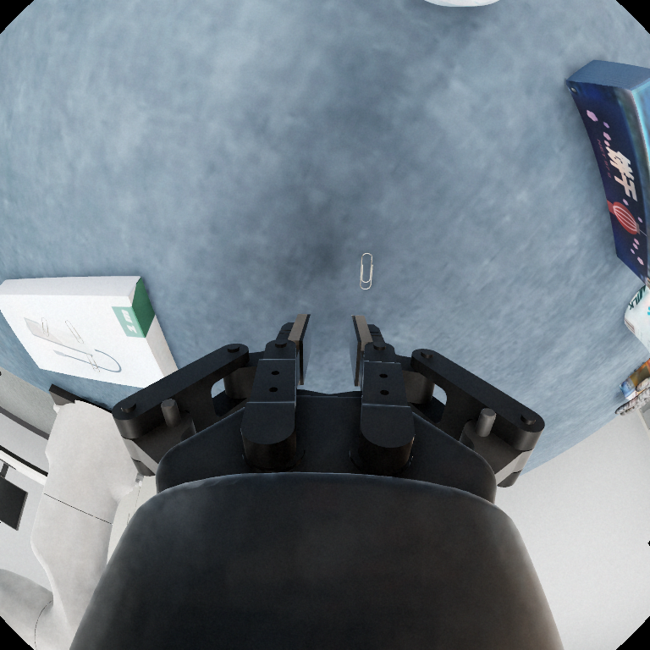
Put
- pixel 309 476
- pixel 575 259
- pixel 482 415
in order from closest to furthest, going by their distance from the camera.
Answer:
pixel 309 476 < pixel 482 415 < pixel 575 259

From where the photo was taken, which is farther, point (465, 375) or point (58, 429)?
point (58, 429)

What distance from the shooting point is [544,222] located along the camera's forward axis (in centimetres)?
15.6

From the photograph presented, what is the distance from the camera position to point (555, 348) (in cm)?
24.5

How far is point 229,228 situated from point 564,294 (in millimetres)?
264

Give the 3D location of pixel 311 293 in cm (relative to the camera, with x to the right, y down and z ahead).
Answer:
(-0.9, -2.1, 20.0)

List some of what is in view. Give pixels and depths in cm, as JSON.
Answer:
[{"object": "striped knitted glove", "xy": [630, 408], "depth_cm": 31.7}]

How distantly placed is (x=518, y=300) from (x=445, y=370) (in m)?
0.15

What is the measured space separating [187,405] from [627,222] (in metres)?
0.27

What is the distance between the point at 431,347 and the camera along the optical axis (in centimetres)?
23.9

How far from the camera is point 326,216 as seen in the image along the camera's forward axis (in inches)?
6.39

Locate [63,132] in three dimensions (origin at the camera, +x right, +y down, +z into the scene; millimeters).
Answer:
(-162, -119, 107)

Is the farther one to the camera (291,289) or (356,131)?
(291,289)

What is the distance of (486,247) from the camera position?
0.17 meters

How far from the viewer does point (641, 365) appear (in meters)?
0.28

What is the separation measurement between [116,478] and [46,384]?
17.6cm

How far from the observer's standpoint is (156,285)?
0.19 meters

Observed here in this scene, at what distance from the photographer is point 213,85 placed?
10.8 cm
